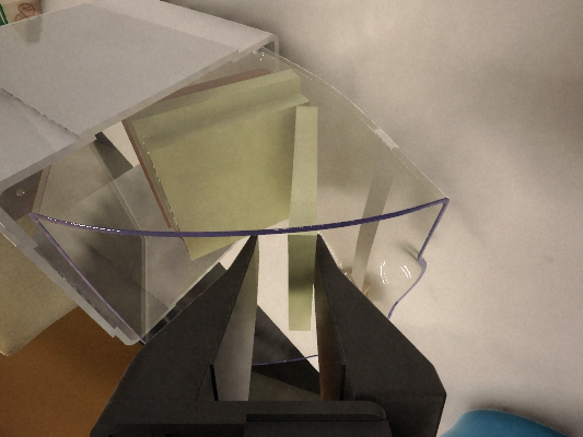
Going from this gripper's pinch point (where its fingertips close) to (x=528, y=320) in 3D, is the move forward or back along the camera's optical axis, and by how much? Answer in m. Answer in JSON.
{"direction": "forward", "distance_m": 0.040}

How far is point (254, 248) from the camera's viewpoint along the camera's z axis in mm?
131

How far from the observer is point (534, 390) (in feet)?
0.725

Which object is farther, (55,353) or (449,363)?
(55,353)

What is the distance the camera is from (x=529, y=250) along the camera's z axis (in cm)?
15.9

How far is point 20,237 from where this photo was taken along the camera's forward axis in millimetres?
107

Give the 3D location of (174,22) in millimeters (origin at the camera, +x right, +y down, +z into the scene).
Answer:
(-60, -101, 174)

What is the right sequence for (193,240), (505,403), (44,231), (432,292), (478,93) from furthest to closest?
(505,403)
(432,292)
(193,240)
(478,93)
(44,231)

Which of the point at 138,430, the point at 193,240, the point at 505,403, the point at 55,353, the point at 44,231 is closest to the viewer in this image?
the point at 138,430

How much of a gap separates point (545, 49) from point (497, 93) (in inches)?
0.76

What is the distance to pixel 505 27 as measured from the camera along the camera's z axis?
0.112 metres

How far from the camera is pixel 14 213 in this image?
21.5cm

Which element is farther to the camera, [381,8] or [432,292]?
[432,292]

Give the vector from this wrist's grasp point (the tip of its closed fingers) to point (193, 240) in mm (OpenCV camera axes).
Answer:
(-51, 0, 36)

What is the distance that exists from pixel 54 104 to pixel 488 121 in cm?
16.4

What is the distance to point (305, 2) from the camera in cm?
14.9

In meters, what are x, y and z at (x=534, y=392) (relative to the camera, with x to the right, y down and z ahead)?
(0.163, 0.117, 0.222)

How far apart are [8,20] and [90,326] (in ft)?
5.223

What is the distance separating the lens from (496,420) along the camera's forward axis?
0.247m

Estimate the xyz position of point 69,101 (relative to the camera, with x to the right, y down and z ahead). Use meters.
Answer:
(-0.079, -0.042, 0.121)

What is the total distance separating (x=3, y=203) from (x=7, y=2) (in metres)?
0.181

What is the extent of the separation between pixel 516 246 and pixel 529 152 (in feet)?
0.170

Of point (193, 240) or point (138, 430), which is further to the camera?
point (193, 240)

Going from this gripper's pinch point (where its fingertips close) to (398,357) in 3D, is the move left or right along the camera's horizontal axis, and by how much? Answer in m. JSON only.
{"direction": "right", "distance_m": 0.028}

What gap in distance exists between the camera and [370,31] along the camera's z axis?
14.0 cm

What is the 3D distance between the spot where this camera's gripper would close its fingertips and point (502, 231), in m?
0.106

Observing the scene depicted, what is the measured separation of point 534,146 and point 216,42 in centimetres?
14.2
